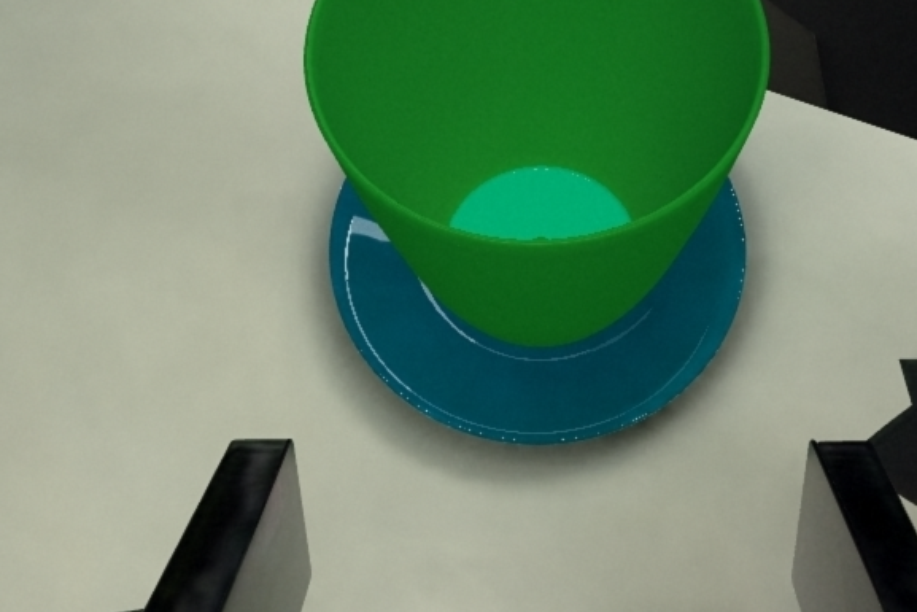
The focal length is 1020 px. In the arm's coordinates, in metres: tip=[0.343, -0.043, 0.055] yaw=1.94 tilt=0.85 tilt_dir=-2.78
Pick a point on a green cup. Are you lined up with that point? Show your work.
Green cup: at (491, 5)
Spot straight below the gripper: (546, 587)
Gap right in the image: about -0.012 m
Gap up in the image: about 0.110 m
Image right, in the arm's axes = (cos(yaw), sin(yaw)) = (cos(1.94), sin(1.94)) = (-0.361, 0.933)
Image up, in the arm's axes = (-sin(yaw), cos(yaw)) = (-0.933, -0.361)
Move = gap right * image right + gap up * image up = -0.012 * (-0.361, 0.933) + 0.110 * (-0.933, -0.361) = (-0.098, -0.051) m
Target = tip + move = (0.343, -0.043) + (-0.098, -0.051) = (0.245, -0.094) m
Length of the move = sqrt((-0.098)^2 + (-0.051)^2) = 0.110 m
Lined up (within 0.02 m)? 0.110 >= 0.02, so no
